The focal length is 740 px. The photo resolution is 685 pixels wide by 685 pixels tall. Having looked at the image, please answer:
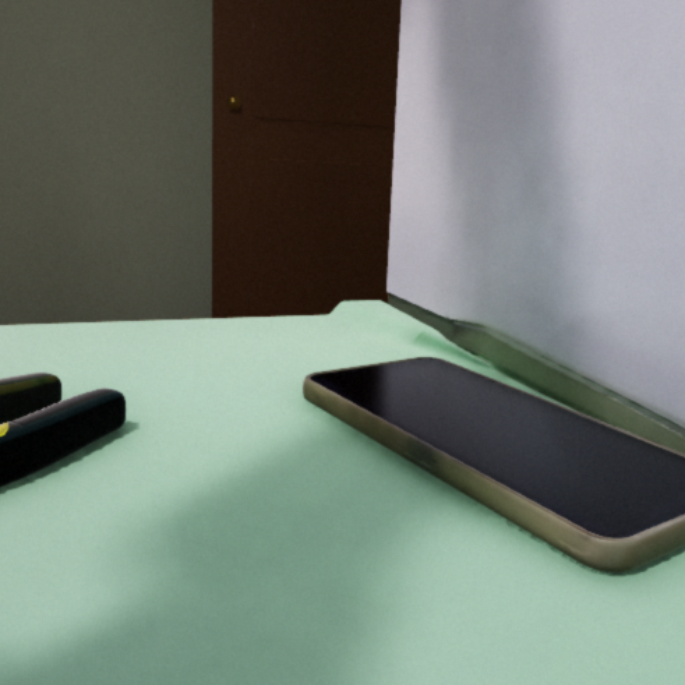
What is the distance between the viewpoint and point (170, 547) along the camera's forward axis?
0.20m

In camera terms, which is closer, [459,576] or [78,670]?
[78,670]

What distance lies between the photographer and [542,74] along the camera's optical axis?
319 mm

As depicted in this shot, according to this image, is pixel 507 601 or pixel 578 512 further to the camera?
pixel 578 512

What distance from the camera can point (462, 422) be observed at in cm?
27.4

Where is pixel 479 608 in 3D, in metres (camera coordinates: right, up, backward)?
(0.033, -0.063, -0.177)

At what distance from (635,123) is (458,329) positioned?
0.16 metres

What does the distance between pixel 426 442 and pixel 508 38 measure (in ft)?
0.67

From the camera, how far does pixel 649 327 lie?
27.6 cm

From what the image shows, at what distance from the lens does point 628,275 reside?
284 mm

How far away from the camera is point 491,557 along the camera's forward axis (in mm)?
200

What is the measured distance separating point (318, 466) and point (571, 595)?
9.8 cm

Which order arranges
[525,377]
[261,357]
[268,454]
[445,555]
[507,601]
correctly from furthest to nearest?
[261,357]
[525,377]
[268,454]
[445,555]
[507,601]

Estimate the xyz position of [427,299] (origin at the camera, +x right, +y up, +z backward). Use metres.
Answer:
(0.051, 0.026, -0.438)

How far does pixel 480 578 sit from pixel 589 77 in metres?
0.21

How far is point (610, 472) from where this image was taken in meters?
0.23

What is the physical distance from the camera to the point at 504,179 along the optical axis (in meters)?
0.35
